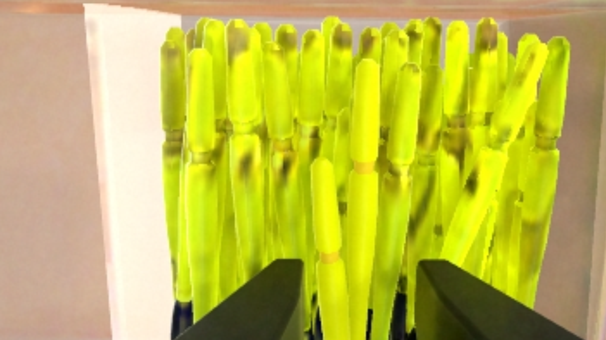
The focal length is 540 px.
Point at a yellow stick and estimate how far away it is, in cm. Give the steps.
Pixel: (479, 214)
Edge pixels: (438, 150), (528, 162)
Size in the image = √((528 − 438)² + (162 − 150)²) = 91 px
Actual size ≈ 1.3 cm
Depth = focal length × actual size / size in the image = 540 × 1.3 / 91 = 7.7 cm
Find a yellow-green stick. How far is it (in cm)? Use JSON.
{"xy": [240, 66], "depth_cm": 7.2}
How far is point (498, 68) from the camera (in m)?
0.08
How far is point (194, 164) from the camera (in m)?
0.07
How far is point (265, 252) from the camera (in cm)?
8.6
